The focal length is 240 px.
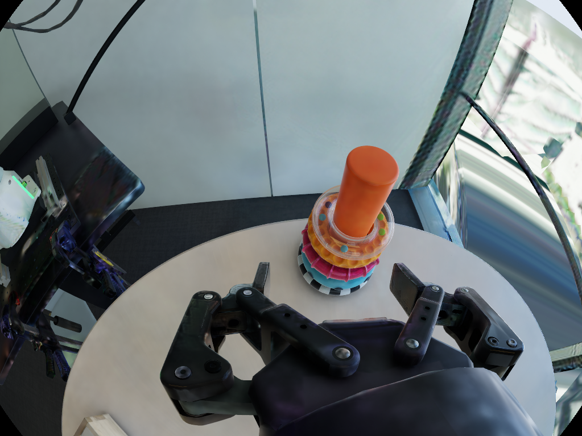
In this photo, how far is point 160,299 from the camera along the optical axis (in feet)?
0.956

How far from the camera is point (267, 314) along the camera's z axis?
0.289 feet

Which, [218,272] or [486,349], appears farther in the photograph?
[218,272]

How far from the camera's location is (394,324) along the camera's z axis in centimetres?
8.9

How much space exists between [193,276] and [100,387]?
245 millimetres

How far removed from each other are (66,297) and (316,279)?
1.389 metres

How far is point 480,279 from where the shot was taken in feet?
0.991

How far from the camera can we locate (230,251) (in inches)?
13.15

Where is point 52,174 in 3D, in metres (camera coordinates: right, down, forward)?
(-0.637, -0.116, 0.399)

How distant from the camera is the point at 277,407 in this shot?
2.07 inches

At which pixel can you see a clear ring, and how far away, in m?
(322,210), 0.222 m

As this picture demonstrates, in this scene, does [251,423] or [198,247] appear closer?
[251,423]

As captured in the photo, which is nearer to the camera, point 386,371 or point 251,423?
point 386,371

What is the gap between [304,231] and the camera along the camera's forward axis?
266 millimetres

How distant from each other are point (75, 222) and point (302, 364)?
0.482 m

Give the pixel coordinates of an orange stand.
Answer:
(369, 177)

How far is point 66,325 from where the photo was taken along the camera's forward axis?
342 mm

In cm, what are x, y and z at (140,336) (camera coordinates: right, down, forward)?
(-21.3, 16.7, 26.0)

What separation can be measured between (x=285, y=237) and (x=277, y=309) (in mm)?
256
